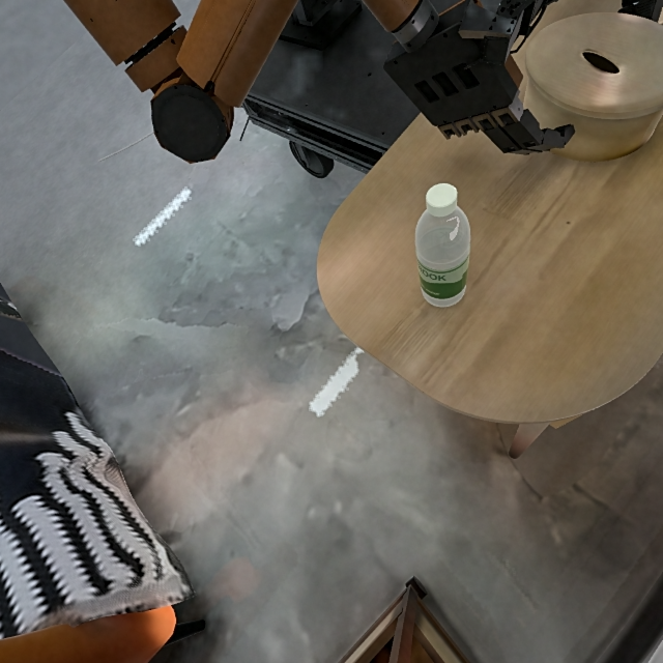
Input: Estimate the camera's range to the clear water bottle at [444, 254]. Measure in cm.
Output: Its depth is about 40.5cm.
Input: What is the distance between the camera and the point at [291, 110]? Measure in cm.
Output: About 92.7cm from the camera.
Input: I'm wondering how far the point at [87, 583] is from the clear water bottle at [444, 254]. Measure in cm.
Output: Around 81.6cm.
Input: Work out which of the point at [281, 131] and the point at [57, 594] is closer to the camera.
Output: It's the point at [57, 594].
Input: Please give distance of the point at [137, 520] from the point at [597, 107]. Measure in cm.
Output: 114.5cm or so.
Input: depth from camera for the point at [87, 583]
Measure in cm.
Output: About 65.7cm.
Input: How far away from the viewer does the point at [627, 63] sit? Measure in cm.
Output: It's roughly 49.8cm from the lens.
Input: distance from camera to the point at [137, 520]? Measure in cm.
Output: Depth: 85.5cm.
